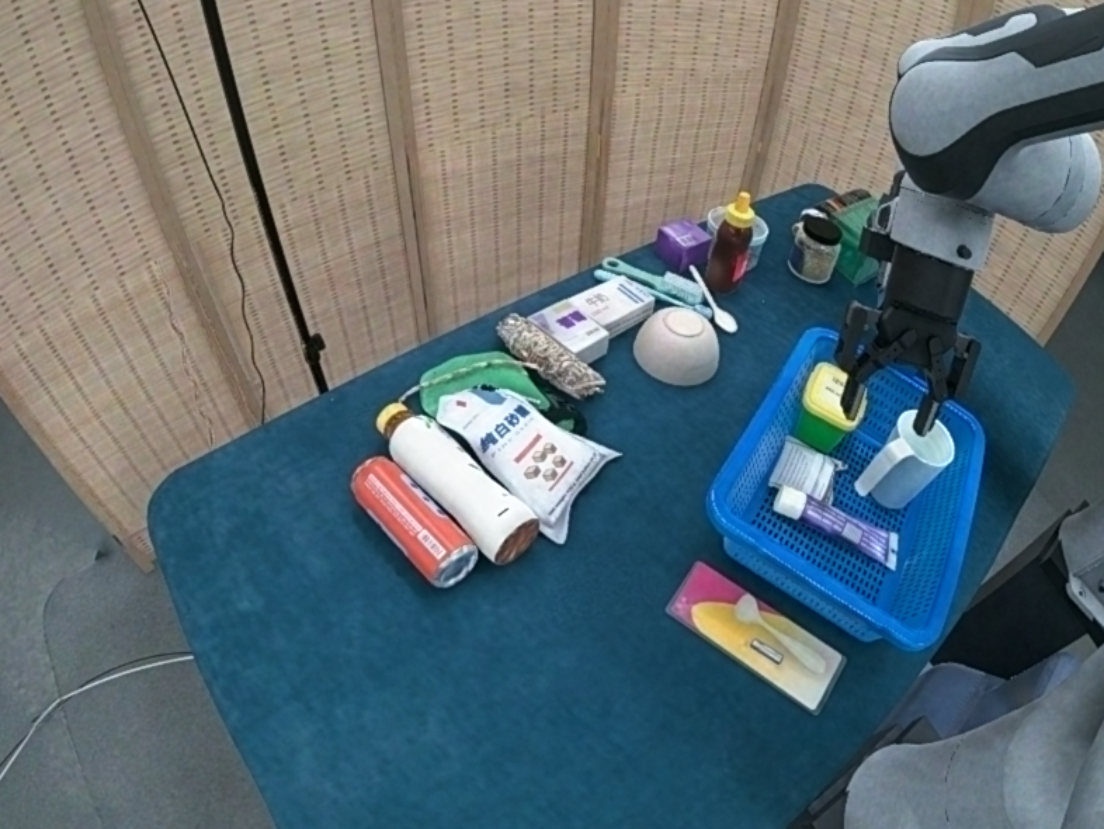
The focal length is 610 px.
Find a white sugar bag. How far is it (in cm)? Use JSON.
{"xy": [524, 437], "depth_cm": 65.7}
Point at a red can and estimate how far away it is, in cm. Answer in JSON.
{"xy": [447, 551], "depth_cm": 56.6}
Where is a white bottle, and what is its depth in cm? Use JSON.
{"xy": [445, 474], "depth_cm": 61.5}
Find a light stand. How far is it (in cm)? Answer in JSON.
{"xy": [240, 124], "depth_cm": 65.6}
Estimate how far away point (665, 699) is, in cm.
52.6
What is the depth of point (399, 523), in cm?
59.3
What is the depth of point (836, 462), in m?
0.651
